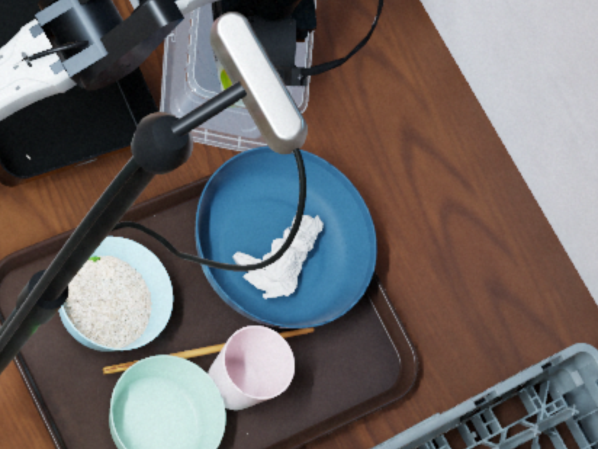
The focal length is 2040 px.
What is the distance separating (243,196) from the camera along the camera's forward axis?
2177mm

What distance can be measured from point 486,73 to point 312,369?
0.41m

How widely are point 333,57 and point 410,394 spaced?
393 millimetres

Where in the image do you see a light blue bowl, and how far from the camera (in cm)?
(147,265), 208.0 cm

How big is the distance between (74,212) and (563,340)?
570 millimetres

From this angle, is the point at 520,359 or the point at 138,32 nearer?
the point at 138,32

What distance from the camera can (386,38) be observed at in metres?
2.32

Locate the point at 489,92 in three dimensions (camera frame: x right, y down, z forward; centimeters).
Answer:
(21.7, -15.0, 231.4)

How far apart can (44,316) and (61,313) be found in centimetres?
56.1

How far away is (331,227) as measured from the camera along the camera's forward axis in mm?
2200

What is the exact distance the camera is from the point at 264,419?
210.3 centimetres

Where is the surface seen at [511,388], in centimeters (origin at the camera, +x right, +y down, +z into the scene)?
(22.0, 17.0, 210.9)

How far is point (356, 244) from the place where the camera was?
2184 mm

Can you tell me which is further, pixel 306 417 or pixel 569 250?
pixel 569 250

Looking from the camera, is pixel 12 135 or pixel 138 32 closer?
pixel 138 32

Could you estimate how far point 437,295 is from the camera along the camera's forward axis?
2232mm

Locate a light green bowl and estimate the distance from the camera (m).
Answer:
(173, 422), 2.063 m

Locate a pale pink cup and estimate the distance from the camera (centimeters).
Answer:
(241, 381), 210.5 centimeters

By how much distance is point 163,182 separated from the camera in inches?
84.94

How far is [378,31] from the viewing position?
2320 millimetres
